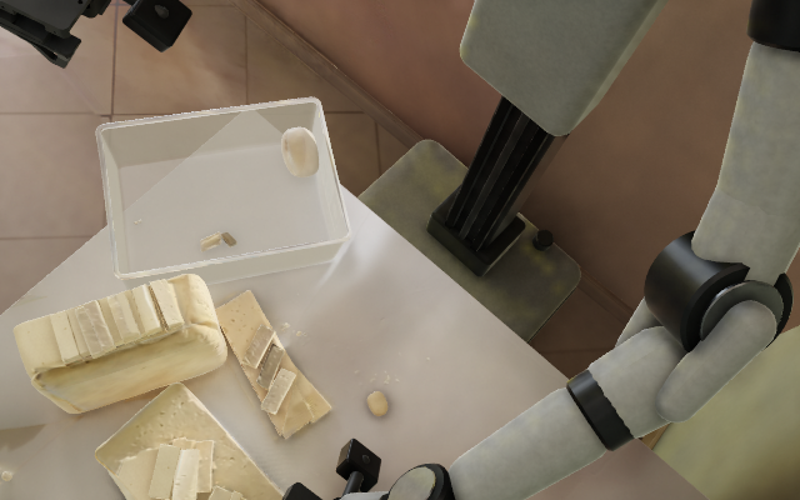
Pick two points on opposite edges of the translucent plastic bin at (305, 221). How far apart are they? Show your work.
Real span ≈ 26.8 cm
Edges: (106, 210), (338, 180)
Span in the image = √((338 - 106)² + (210 - 180)²) = 234 px
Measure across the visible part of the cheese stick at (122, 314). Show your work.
Real span ≈ 4.9 cm
Edges: (115, 295), (132, 341)
Span in the image = √((132 - 115)² + (341 - 295)²) = 49 px
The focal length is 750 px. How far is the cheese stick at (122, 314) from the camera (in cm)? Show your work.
Depth = focal length × real span / span in the image = 750 × 4.9 / 49 = 75.0 cm
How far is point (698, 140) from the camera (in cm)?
125.0
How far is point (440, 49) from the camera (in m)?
1.547
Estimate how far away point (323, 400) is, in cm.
88.2
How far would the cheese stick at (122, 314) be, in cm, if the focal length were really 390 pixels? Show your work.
Depth = focal length × real span / span in the image = 390 × 4.9 / 49 = 39.0 cm
